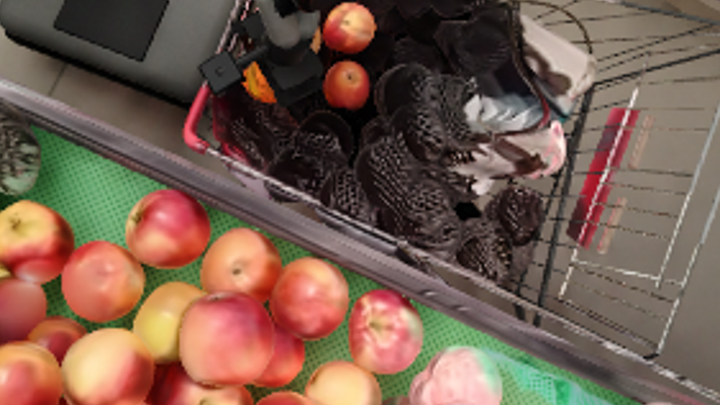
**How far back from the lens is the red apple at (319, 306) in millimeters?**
~579 mm

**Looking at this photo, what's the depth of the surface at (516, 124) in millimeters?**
~851 mm

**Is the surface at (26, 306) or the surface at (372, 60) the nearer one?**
the surface at (26, 306)

